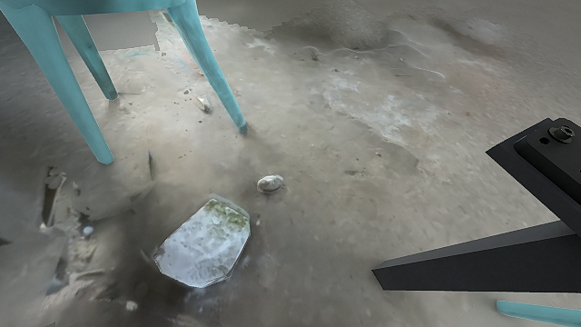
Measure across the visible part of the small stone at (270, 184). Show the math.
True size ≈ 6.7 cm
Opposite edges: (257, 184), (282, 184)
Size in the image = 282 - 257 = 25 px
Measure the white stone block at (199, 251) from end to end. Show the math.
True size ≈ 18.0 cm
Opposite edges: (183, 282), (225, 205)
Size in the image = √((225 - 183)² + (282 - 205)²) = 88 px
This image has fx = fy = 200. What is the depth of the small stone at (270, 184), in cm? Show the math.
Depth = focal length · true size / size in the image = 200 · 6.7 / 25 = 53.6 cm
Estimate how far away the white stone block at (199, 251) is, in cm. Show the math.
Depth = focal length · true size / size in the image = 200 · 18.0 / 88 = 40.9 cm
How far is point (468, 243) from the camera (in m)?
0.273
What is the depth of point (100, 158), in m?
0.545
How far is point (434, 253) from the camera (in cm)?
31.6
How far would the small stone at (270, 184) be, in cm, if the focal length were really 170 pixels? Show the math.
Depth = focal length · true size / size in the image = 170 · 6.7 / 25 = 45.6 cm
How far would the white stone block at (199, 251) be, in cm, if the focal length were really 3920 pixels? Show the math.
Depth = focal length · true size / size in the image = 3920 · 18.0 / 88 = 801.8 cm
